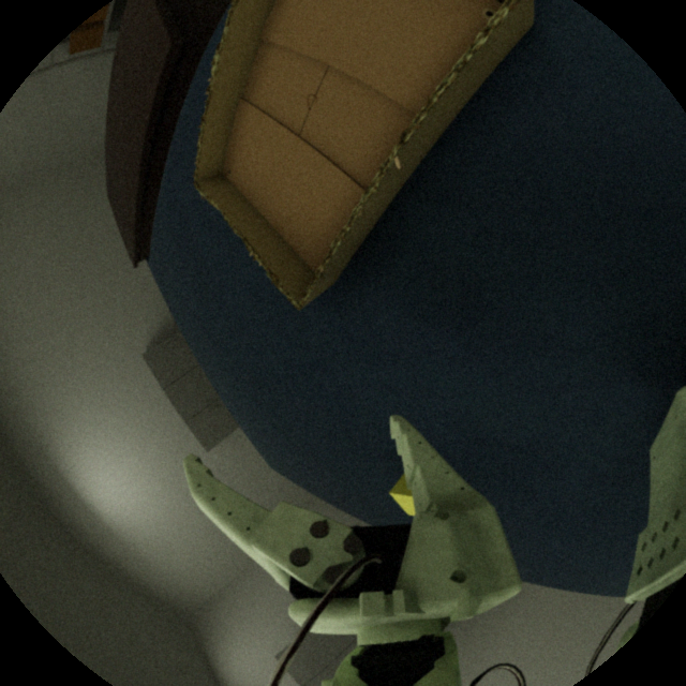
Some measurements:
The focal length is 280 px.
Question: Is the brown cardboard box located at (286, 161) more than 10 inches from where the picture was taken?
Answer: no

Question: Is point (255, 89) or point (431, 526) the nearer one?
Answer: point (431, 526)

Question: What distance separates point (363, 212) from the camera (inches)?
Answer: ~5.1 inches

Question: How much farther from the viewer is point (197, 238) than point (370, 93) (inches)?
Answer: ~9.2 inches

Question: Can you tell how far point (296, 34) is from the camera (inches)?
Answer: ~4.0 inches

Question: Give me the direct distance from point (431, 526) to the brown cardboard box located at (286, 161). Answer in inches.
Answer: ~8.5 inches

Question: Distance of point (348, 59) from the lens (inches)?
Answer: ~3.9 inches

